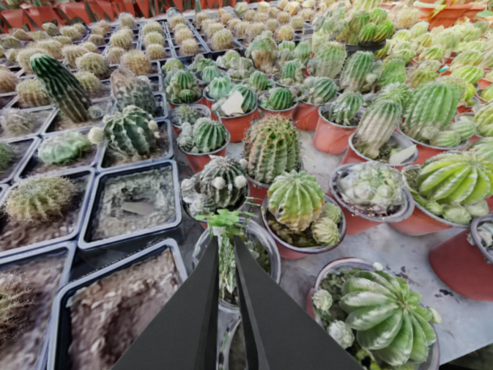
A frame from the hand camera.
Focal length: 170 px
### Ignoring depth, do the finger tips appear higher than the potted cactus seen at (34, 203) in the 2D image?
No.

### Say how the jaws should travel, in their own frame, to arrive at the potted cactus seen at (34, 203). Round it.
27 centimetres to the left / 6 centimetres down / 14 centimetres forward.

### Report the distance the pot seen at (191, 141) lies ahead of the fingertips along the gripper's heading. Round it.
About 29 centimetres.

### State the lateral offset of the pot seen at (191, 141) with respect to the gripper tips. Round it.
6 centimetres to the left.

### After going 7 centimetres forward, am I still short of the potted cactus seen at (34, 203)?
Yes.

